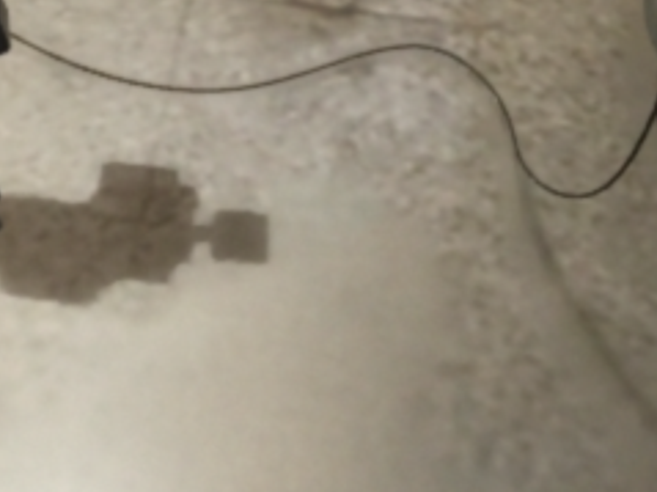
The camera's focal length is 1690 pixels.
| depth of point <15, 147> | 1.60 m. |
| depth of point <9, 125> | 1.62 m. |
| depth of point <215, 166> | 1.61 m. |
| depth of point <72, 224> | 1.56 m. |
| depth of point <611, 17> | 1.77 m. |
